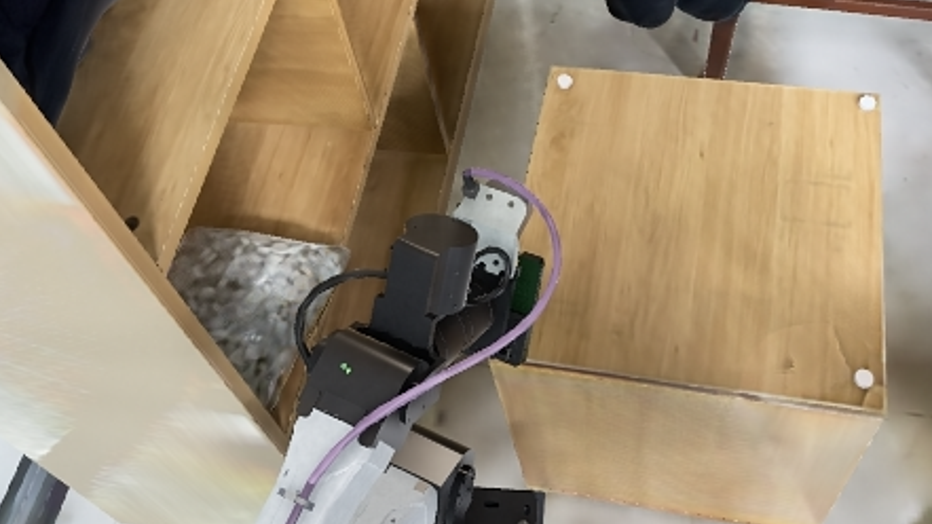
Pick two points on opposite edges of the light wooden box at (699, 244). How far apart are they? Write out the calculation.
Real size ≈ 55.2 cm
Edge pixels: (676, 513), (714, 80)
Size in the image = √((714 - 676)² + (513 - 80)²) = 435 px
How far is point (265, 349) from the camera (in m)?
1.046
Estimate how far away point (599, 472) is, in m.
1.275
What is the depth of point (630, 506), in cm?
136.3
